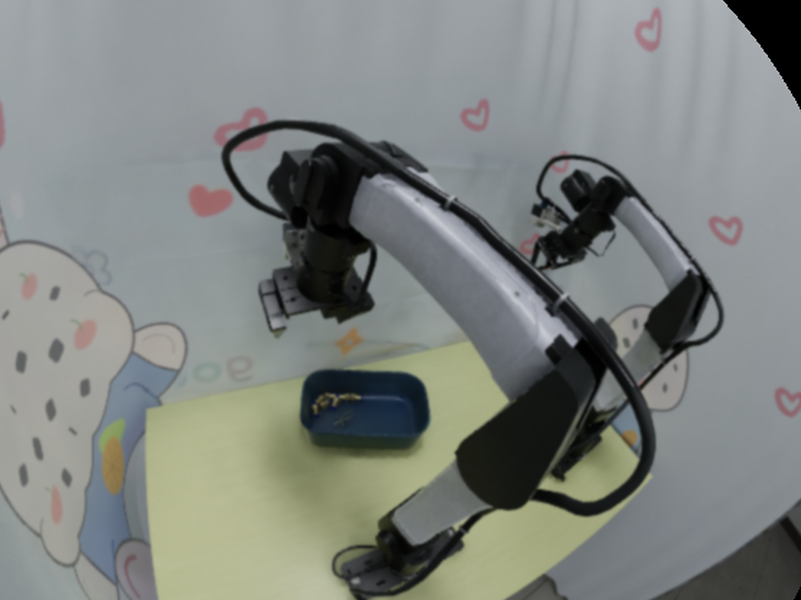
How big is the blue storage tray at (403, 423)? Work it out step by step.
Physical span ≈ 25.1 cm
Opposite edges: (300, 407), (429, 412)
Span in pixels = √((429 − 300)² + (412 − 407)²) = 129 px
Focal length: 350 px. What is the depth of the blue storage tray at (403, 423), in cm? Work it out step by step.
Depth = focal length × physical span ÷ span in pixels = 350 × 25.1 ÷ 129 = 68.1 cm
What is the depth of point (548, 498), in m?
0.204
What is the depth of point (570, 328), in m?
0.180
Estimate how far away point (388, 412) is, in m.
0.740
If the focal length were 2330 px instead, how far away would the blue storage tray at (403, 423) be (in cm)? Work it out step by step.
Depth = focal length × physical span ÷ span in pixels = 2330 × 25.1 ÷ 129 = 453.4 cm
